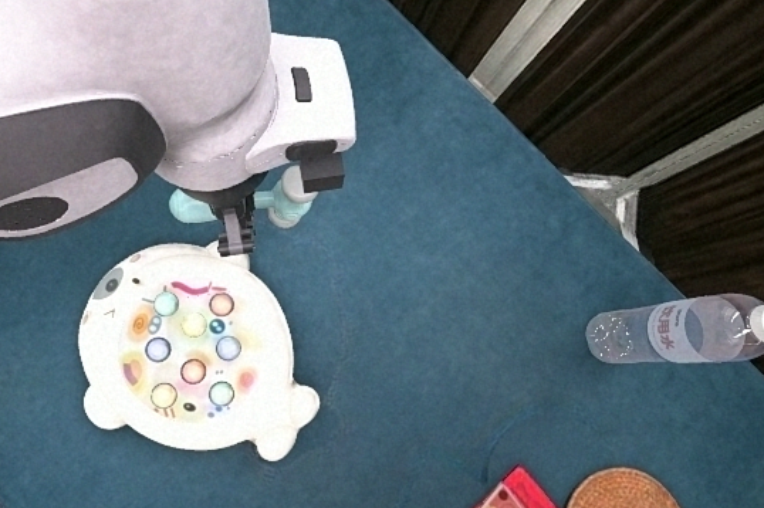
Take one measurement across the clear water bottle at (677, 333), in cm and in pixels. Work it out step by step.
Physical span ≈ 6.0 cm
Opposite edges: (676, 300), (678, 363)
Span in pixels = √((678 − 676)² + (363 − 300)²) = 63 px
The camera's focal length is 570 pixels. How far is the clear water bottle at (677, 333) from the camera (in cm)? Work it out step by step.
Depth = focal length × physical span / span in pixels = 570 × 6.0 / 63 = 54.3 cm
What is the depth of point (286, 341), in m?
0.584
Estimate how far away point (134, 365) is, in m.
0.551
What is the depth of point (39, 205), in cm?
22.9
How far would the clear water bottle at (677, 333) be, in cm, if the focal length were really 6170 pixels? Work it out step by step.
Depth = focal length × physical span / span in pixels = 6170 × 6.0 / 63 = 587.6 cm
